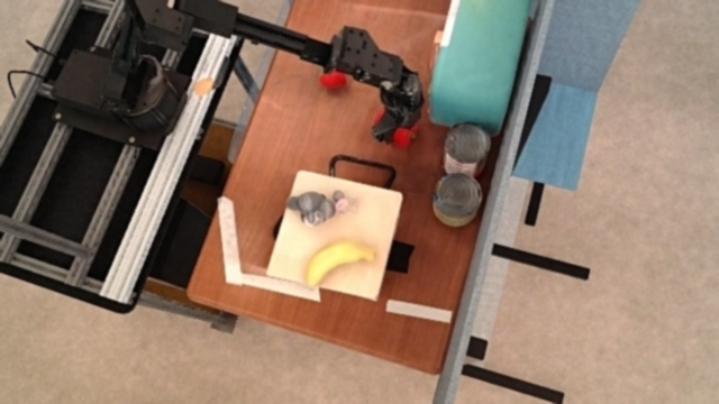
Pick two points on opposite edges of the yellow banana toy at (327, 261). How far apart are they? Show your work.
Actual span ~ 8.1 cm
Opposite edges: (306, 271), (364, 246)
Span in the image = sqrt((364 - 306)**2 + (271 - 246)**2) = 63 px
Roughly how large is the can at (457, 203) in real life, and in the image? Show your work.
Actual span ~ 7.9 cm
Opposite edges: (457, 172), (457, 226)
Span in the image = 226 - 172 = 54 px
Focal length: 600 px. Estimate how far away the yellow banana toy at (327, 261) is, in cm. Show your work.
Depth = focal length * actual span / span in the image = 600 * 8.1 / 63 = 77.1 cm
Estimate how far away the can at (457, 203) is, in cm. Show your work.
Depth = focal length * actual span / span in the image = 600 * 7.9 / 54 = 87.8 cm
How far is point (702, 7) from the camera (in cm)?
165.7
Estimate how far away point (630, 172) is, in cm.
155.0
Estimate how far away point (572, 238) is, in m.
1.52
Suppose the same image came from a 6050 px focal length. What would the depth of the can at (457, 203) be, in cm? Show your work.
Depth = focal length * actual span / span in the image = 6050 * 7.9 / 54 = 885.1 cm
